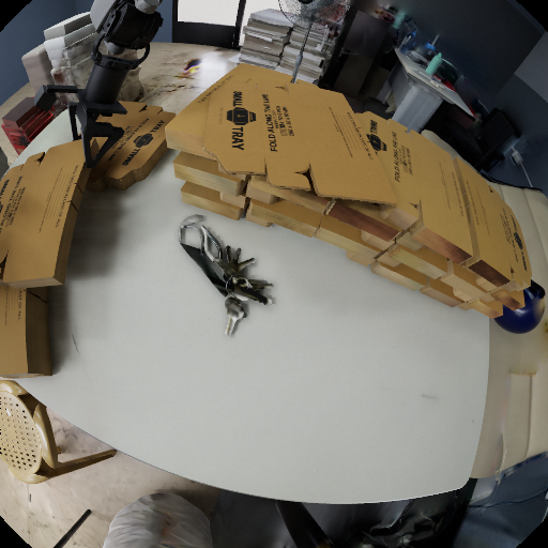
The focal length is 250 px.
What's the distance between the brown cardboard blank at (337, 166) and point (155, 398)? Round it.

14 inches

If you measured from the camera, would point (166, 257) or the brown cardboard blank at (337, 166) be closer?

the brown cardboard blank at (337, 166)

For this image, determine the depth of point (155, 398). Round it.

11 inches

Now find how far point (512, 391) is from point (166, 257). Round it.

56 inches

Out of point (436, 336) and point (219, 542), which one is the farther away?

point (219, 542)

